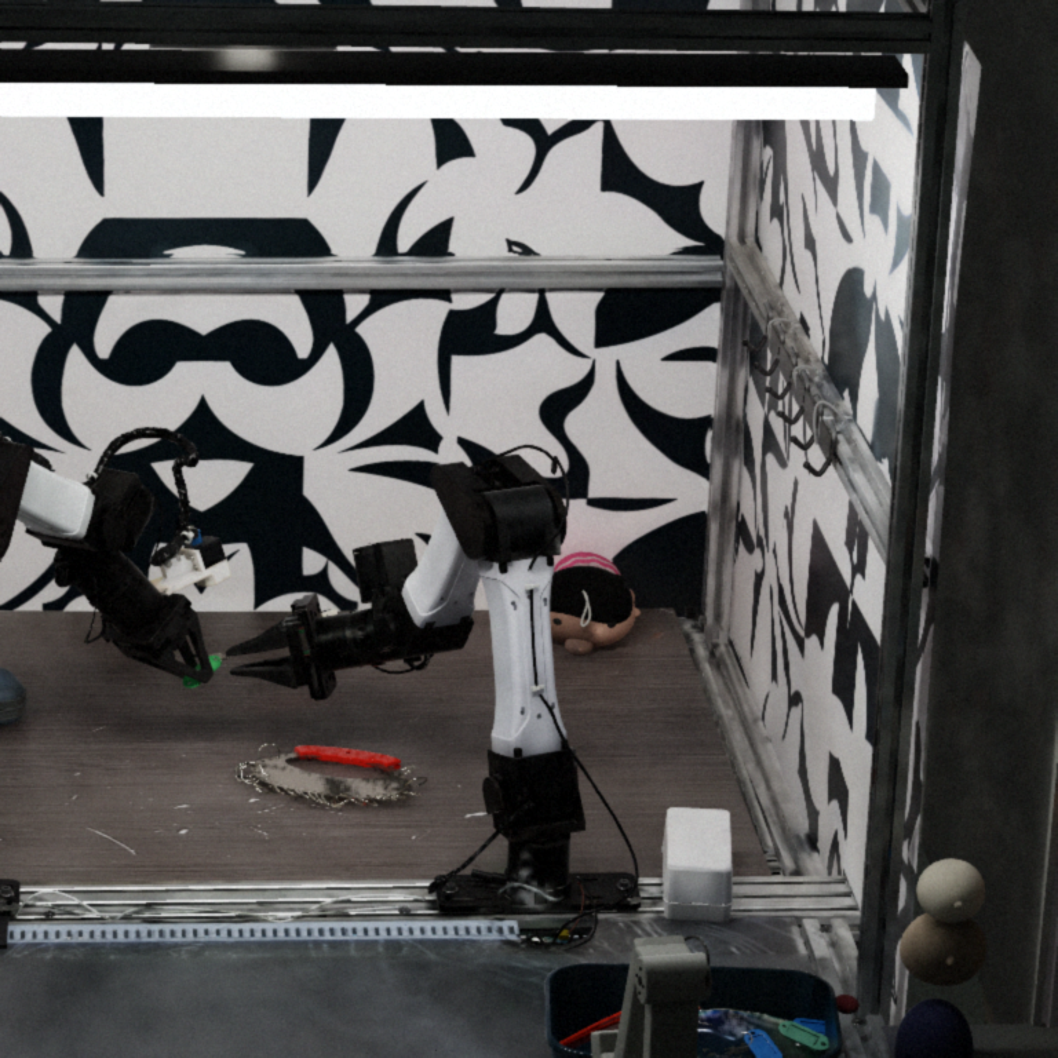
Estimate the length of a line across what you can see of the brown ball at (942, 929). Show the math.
Real size ≈ 12.0 cm
Edges: (942, 859), (942, 986)
Size in the image = 986 - 859 = 127 px
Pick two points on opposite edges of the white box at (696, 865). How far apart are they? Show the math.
Real size ≈ 7.0 cm
Edges: (662, 865), (731, 865)
Size in the image = 731 - 662 = 69 px
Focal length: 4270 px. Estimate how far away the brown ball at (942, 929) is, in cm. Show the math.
Distance from the camera = focal length × real size / size in the image = 4270 × 12.0 / 127 = 403.5 cm
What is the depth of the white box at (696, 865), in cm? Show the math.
Distance from the camera = focal length × real size / size in the image = 4270 × 7.0 / 69 = 433.2 cm
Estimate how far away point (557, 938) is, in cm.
418.3
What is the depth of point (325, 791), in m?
4.436
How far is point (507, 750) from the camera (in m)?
4.185
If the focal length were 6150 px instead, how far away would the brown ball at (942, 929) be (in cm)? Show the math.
Distance from the camera = focal length × real size / size in the image = 6150 × 12.0 / 127 = 581.1 cm
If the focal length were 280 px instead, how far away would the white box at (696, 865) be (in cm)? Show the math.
Distance from the camera = focal length × real size / size in the image = 280 × 7.0 / 69 = 28.4 cm
